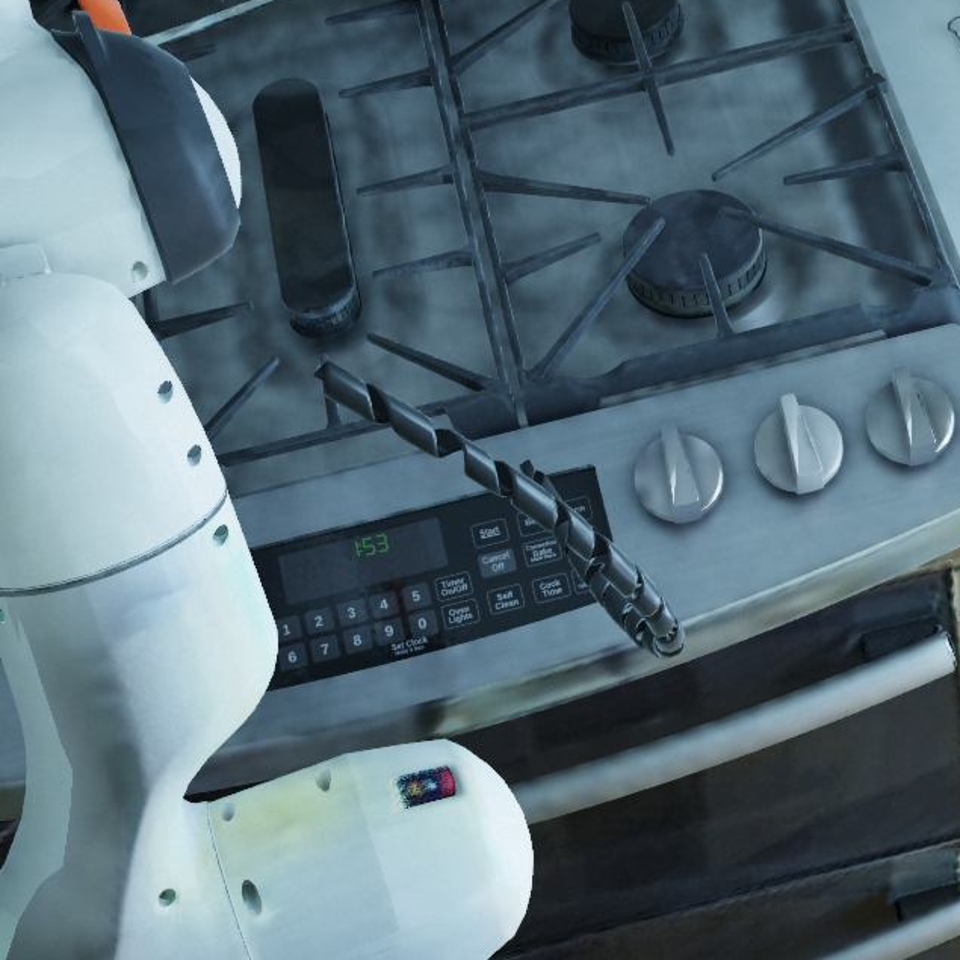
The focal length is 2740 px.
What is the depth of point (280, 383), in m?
1.758
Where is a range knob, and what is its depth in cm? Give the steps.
Position in the image: (814, 452)
Opposite edges: (774, 485), (822, 412)
Apparent size = √((822 - 774)² + (485 - 412)²) = 87 px
Real size ≈ 5.2 cm
Depth = focal length · real size / apparent size = 2740 · 5.2 / 87 = 163.8 cm
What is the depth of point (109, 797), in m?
1.125
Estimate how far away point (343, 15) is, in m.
1.877
